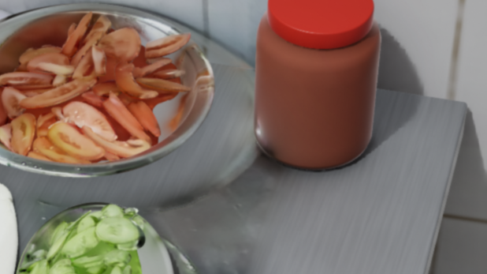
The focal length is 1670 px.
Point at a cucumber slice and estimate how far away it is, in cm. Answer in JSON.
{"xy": [124, 235], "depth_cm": 140.1}
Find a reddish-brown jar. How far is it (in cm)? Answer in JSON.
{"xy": [317, 108], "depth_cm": 152.5}
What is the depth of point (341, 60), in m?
1.496
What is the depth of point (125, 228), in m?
1.407
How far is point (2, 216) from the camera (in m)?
1.521
